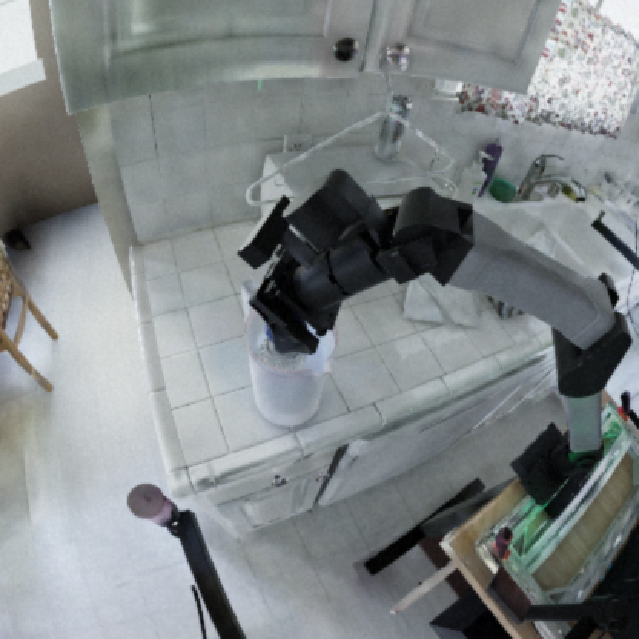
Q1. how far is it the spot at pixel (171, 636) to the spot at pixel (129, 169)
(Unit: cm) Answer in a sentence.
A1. The 3D distance between the spot at pixel (171, 636) and the spot at pixel (129, 169) comes to 151 centimetres.

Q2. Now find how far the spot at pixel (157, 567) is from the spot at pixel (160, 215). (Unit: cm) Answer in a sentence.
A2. The segment joining the spot at pixel (160, 215) and the spot at pixel (157, 567) has a length of 125 centimetres.

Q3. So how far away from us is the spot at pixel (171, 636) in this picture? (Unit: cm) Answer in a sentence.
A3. The z-distance from the camera to the spot at pixel (171, 636) is 98 centimetres.

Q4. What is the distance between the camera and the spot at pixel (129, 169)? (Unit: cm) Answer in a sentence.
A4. The picture puts the spot at pixel (129, 169) at a depth of 72 centimetres.

